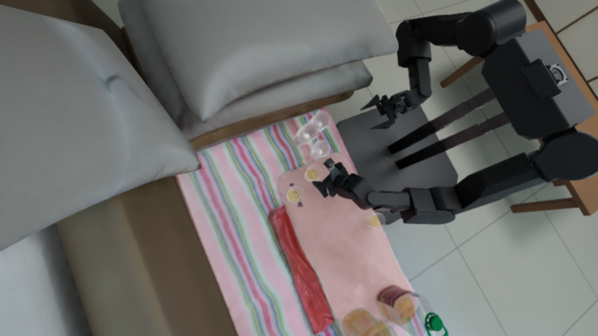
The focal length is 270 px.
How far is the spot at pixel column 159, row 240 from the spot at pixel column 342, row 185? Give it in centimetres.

57.2 cm.

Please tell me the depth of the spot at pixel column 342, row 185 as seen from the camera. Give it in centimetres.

89.9 cm.

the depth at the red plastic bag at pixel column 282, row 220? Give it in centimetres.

104.6 cm.

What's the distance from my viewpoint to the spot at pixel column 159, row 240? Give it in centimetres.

74.4 cm.

